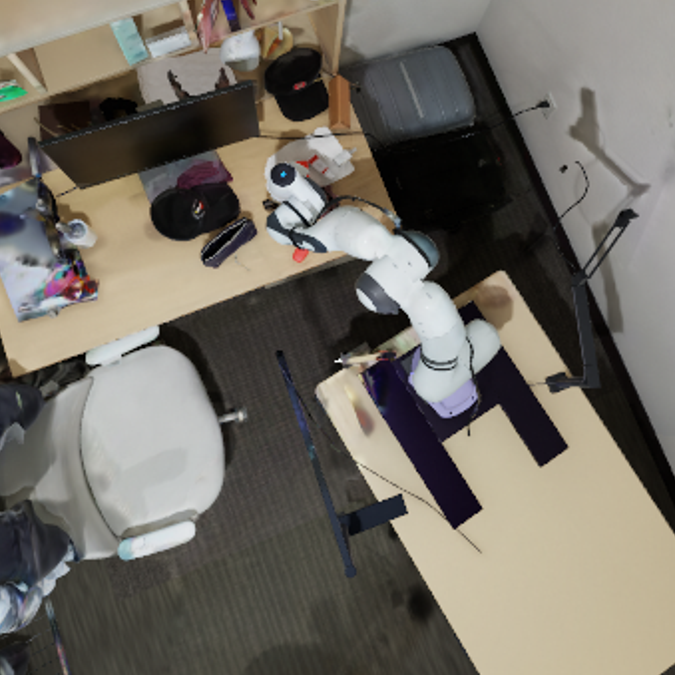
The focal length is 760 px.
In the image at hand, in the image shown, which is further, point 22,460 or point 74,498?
point 74,498

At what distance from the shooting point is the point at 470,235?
312.2 centimetres

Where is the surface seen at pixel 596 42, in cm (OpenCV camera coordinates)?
(80.7, -91.8, 221.5)

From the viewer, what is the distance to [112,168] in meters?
2.04

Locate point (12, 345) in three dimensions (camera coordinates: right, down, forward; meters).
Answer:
(-0.939, 0.007, 2.257)

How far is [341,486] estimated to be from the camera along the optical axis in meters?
3.04

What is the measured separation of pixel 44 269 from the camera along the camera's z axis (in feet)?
7.40

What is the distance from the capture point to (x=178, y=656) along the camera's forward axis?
2.98 meters

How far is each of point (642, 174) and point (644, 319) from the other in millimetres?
613

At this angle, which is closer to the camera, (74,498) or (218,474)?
(74,498)

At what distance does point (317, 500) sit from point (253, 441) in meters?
0.33

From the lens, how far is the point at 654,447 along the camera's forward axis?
10.056 ft

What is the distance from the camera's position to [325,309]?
3.08 meters

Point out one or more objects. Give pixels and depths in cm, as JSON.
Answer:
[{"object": "monitor", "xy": [206, 124], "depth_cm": 195.5}, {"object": "flat colourful rectangle", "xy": [44, 251], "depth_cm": 225.5}, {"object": "black cap", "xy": [295, 90], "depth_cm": 230.6}, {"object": "chair", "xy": [116, 454], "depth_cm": 253.0}]

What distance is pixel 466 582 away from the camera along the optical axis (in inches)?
91.00

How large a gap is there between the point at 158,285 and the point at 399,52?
1.48 meters

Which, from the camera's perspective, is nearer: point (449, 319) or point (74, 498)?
point (449, 319)

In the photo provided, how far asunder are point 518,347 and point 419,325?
712mm
